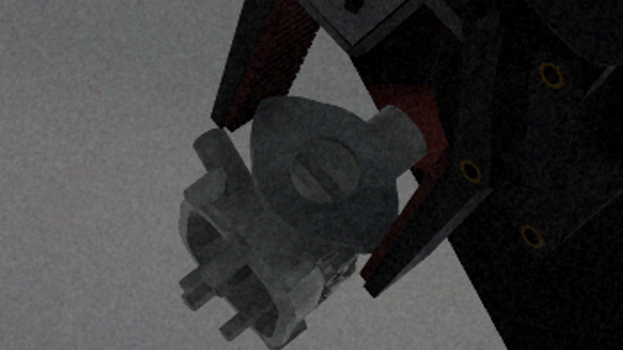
### What is the depth value of point (302,25)? Round it.
15 inches

### Could you estimate how far point (488,147) is from the camera? Round it.
13 inches

### How much more remote from the camera is point (234,258) than point (543,215)? Round it.
3 inches

### Which is further into the scene, point (500,74) or point (266,88)?
point (266,88)

### From this vantage point, how far off is point (498,81)? Round it.
12 inches

### What's the spatial distance between point (543,215) and point (266,88)? Round it.
4 inches

### Say how far point (488,147) is from point (234,258). Round it.
4 inches

